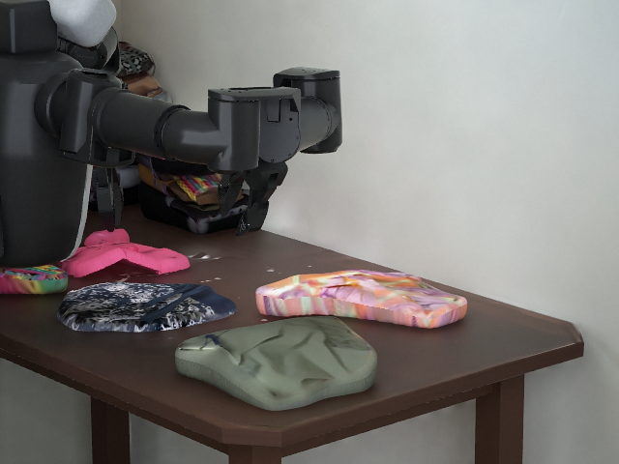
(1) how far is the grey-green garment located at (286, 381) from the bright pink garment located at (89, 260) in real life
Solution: around 2.6 feet
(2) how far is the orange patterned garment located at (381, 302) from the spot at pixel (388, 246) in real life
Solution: around 1.3 feet
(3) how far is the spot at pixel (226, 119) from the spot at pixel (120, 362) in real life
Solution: around 2.1 feet
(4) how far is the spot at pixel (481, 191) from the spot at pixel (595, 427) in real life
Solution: around 1.6 feet
